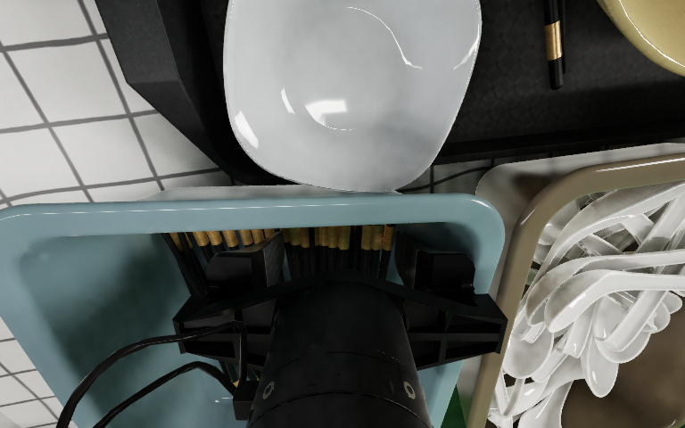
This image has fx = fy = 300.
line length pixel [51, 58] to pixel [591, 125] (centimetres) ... 34
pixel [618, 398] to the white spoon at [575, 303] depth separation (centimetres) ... 10
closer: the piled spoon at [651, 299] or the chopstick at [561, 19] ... chopstick
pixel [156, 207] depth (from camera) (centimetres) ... 11
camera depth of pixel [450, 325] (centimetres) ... 13
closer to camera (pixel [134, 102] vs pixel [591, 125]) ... pixel [134, 102]
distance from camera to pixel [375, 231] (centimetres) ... 20
